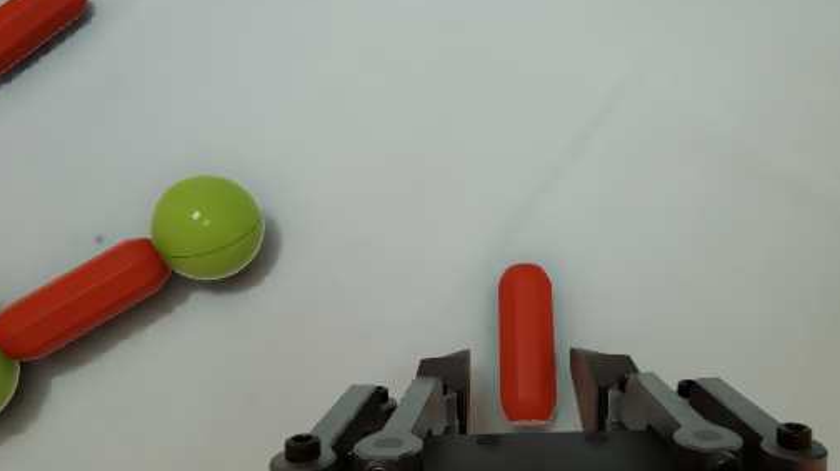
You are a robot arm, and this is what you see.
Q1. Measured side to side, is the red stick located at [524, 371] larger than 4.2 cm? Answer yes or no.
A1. no

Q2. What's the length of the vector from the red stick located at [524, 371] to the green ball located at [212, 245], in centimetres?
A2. about 10.3 cm

